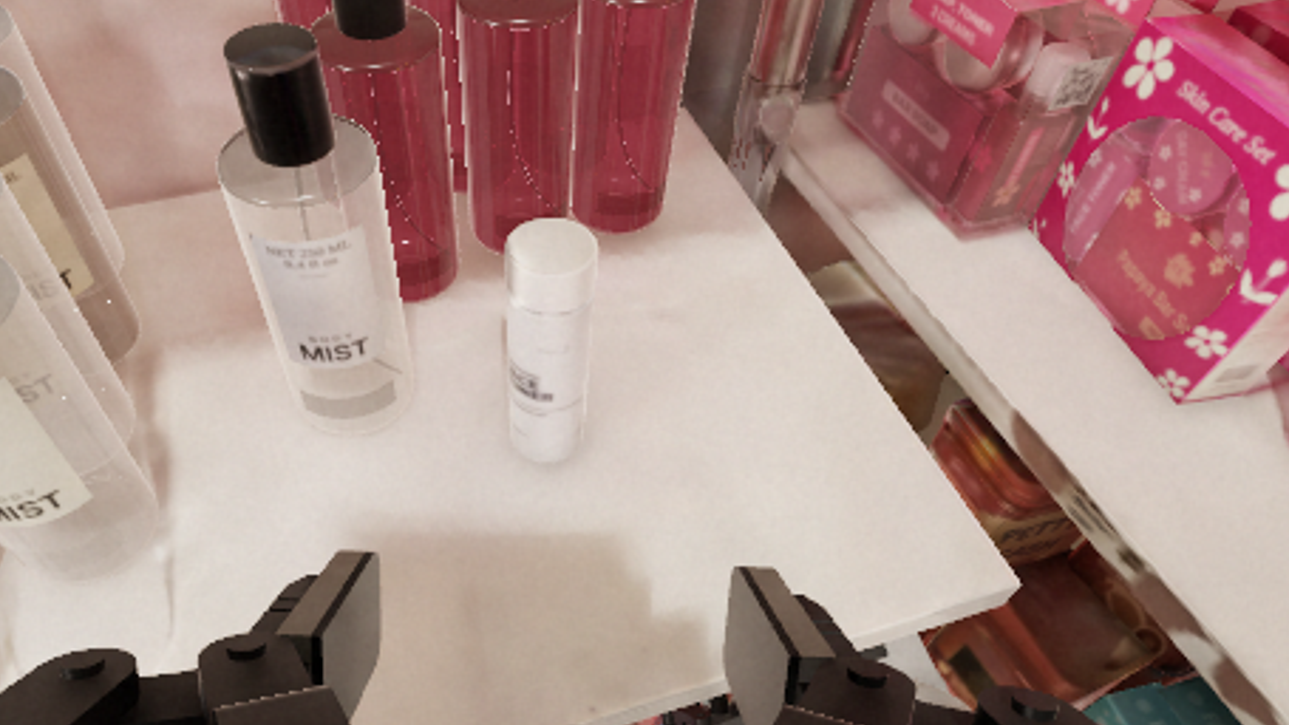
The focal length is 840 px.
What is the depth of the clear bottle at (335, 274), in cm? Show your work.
Real span ≈ 5.2 cm
Edge pixels: (255, 288), (396, 265)
Span in the image = √((396 − 255)² + (288 − 265)²) = 143 px
Depth = focal length × real span / span in the image = 840 × 5.2 / 143 = 30.5 cm
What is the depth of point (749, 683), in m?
0.136
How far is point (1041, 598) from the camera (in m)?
0.523
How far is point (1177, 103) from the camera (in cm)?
37.1
